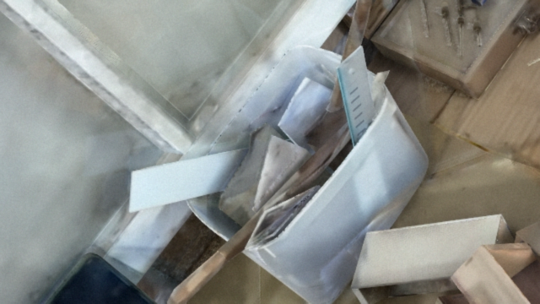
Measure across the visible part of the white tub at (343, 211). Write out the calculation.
True size ~ 16.9 cm
Edges: (285, 284), (402, 114)
Size in the image = sqrt((402 - 285)**2 + (284 - 114)**2) = 206 px
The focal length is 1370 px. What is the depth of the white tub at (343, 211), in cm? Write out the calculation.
Distance from the camera = focal length * true size / size in the image = 1370 * 16.9 / 206 = 112.4 cm
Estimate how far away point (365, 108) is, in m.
1.076
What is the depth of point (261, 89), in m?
1.174
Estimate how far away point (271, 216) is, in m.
1.092
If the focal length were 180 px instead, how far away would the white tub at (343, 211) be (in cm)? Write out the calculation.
Distance from the camera = focal length * true size / size in the image = 180 * 16.9 / 206 = 14.8 cm
